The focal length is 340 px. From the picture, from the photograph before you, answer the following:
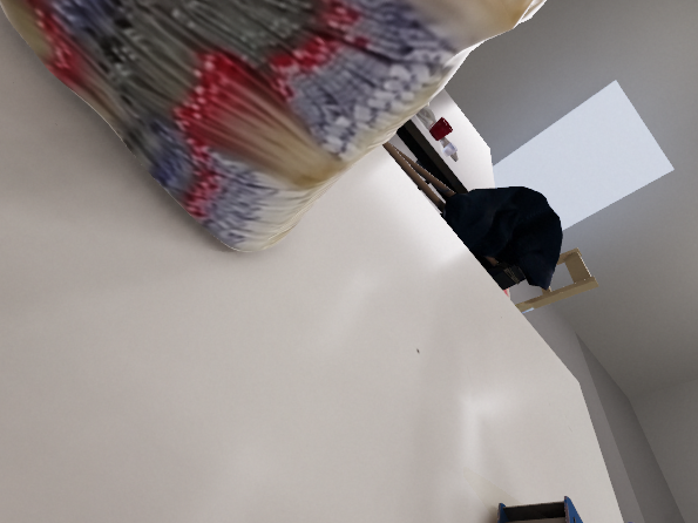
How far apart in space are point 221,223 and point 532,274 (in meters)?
1.07

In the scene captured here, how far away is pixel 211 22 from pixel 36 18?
0.357ft

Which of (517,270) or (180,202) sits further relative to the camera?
(517,270)

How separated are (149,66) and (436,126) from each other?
1.34m

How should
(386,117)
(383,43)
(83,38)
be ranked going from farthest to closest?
(83,38), (386,117), (383,43)

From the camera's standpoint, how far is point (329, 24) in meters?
0.13

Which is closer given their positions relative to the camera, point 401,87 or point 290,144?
point 401,87

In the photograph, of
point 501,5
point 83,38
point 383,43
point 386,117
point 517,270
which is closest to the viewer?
point 501,5

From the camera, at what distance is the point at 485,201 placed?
3.424 feet

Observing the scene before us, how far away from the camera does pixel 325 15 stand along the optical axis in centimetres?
12.9

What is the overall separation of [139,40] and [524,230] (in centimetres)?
117.1

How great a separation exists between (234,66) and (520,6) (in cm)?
12.2

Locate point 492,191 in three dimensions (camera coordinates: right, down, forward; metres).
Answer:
(0.465, -0.232, 1.058)

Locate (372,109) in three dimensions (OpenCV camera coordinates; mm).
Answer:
(11, -68, 147)

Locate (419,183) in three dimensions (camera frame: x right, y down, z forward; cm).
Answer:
(22.9, -25.7, 106.6)

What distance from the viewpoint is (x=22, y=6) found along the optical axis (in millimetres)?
180

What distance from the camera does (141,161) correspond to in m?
0.21

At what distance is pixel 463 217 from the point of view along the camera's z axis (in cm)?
102.7

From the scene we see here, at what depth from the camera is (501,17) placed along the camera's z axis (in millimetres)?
107

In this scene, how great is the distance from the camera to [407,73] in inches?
5.23

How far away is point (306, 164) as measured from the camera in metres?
0.17

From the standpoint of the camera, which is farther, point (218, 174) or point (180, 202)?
point (180, 202)
